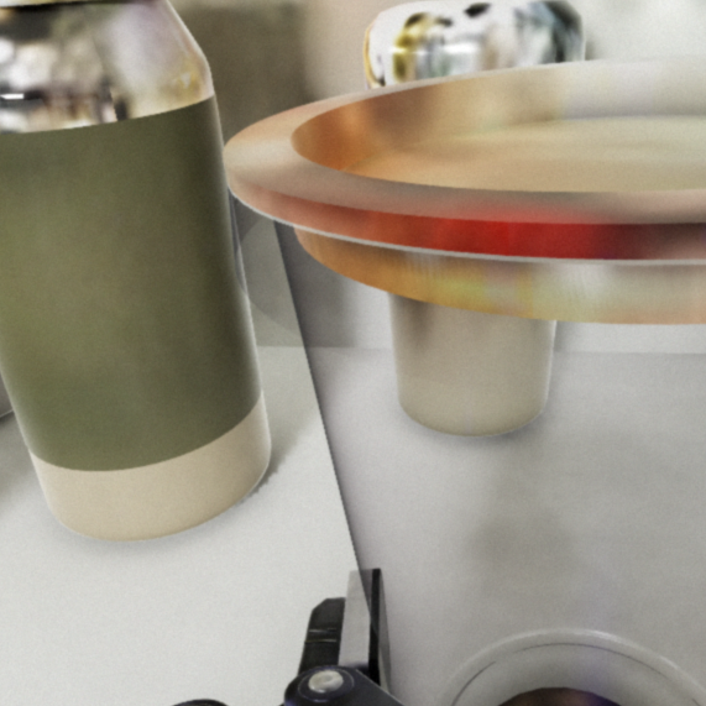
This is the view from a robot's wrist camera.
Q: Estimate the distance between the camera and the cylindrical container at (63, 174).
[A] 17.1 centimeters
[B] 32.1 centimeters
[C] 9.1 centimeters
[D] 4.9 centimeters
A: A
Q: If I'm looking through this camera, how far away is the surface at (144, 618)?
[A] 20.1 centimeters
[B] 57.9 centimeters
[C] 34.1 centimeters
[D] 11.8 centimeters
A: A
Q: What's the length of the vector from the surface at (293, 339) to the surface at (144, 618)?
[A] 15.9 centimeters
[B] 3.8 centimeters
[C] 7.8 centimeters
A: A
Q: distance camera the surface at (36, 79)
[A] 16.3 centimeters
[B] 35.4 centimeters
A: A
